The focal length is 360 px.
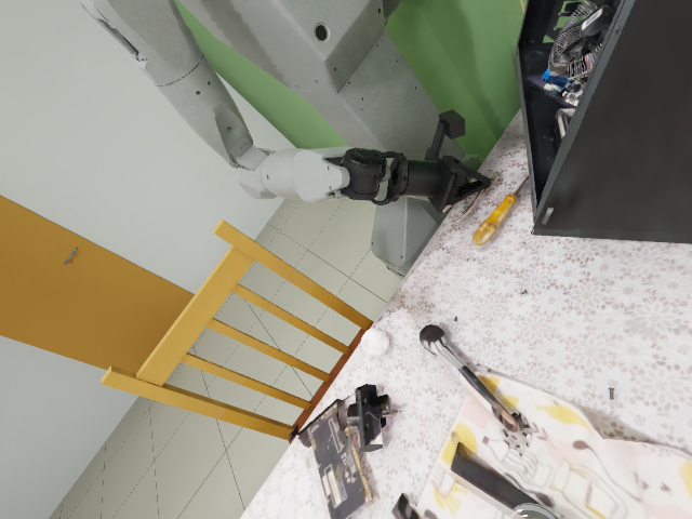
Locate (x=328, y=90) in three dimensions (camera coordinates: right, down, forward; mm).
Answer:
(-37, -352, 756)

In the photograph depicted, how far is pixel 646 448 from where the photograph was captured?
0.33m

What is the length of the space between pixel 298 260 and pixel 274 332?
20.45 inches

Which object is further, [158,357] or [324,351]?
[324,351]

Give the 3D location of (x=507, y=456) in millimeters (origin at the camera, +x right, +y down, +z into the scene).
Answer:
(177, 217, 399)

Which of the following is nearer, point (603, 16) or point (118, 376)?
point (603, 16)

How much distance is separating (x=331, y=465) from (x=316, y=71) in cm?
69.6

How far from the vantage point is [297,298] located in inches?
87.21

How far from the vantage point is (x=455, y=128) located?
20.40 inches

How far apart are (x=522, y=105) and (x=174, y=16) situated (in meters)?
0.59

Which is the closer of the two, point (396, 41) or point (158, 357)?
point (158, 357)

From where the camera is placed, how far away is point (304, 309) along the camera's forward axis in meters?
2.11

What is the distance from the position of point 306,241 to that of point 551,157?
83.66 inches

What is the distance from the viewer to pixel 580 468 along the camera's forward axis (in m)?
0.35

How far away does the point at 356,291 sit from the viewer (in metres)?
1.89

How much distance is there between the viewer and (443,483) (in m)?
0.43

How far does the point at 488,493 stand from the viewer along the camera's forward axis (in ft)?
1.27
